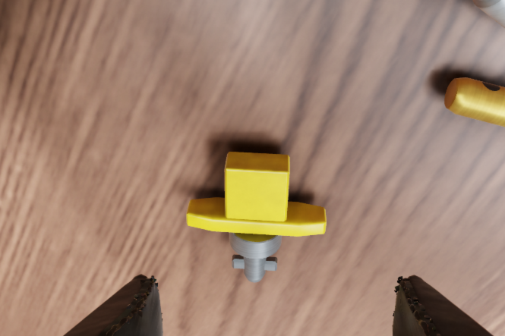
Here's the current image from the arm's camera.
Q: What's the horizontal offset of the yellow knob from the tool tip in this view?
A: 0.005 metres to the left to line up with the yellow knob.
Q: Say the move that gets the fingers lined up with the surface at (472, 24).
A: Shift 0.053 metres to the right and 0.039 metres up.
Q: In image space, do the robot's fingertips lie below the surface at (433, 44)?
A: Yes.
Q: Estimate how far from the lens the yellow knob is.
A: Somewhere near 0.160 metres.
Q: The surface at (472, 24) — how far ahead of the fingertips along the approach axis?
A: Approximately 0.068 metres.
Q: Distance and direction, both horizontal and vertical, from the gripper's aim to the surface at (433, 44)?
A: 0.044 metres to the right and 0.033 metres up, then it's aligned.
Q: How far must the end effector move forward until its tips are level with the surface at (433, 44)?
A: Around 0.069 metres forward.
